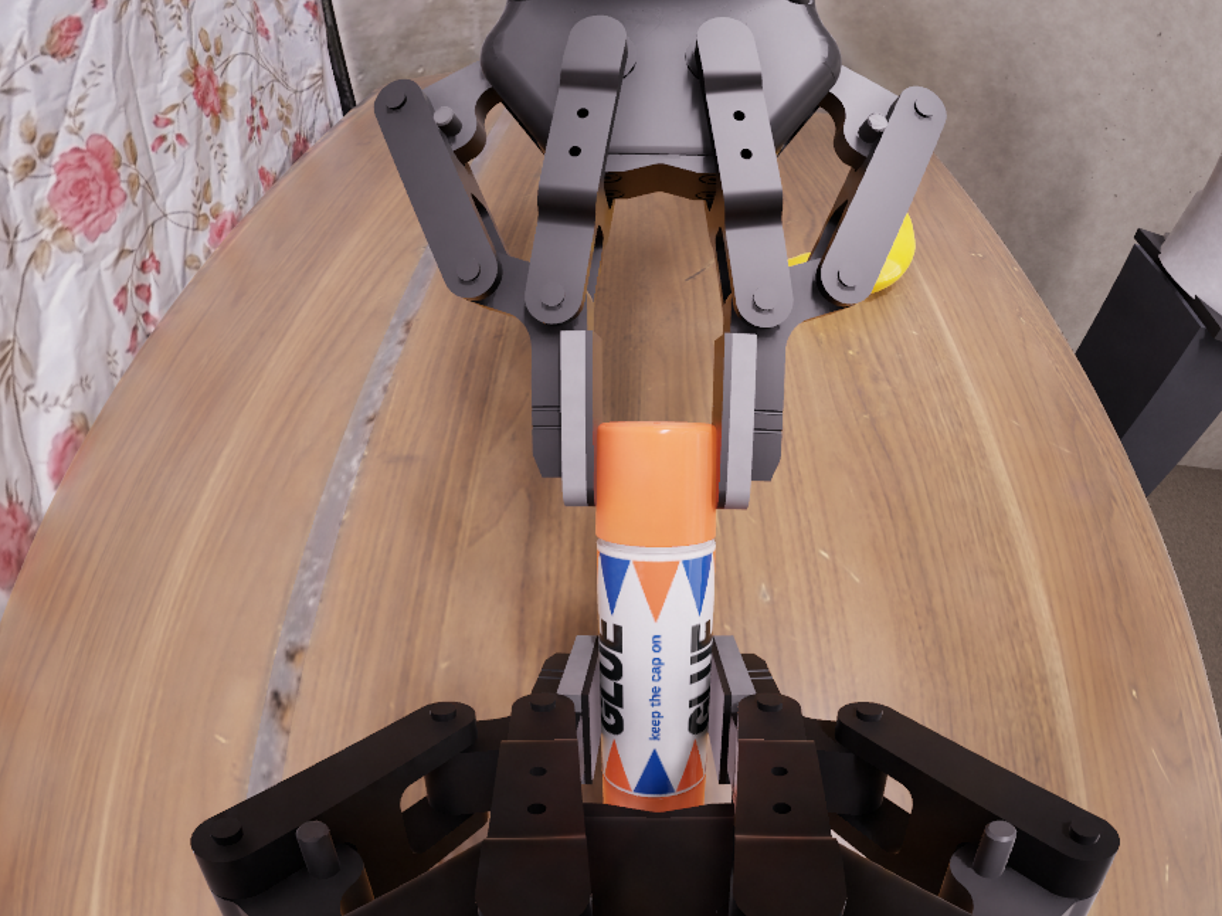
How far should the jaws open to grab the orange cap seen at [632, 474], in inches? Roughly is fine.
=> It measures about 1 inch.
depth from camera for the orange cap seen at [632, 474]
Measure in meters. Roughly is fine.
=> Roughly 0.12 meters from the viewpoint.
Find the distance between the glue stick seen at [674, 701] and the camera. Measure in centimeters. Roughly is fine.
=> Looks like 13 centimeters.
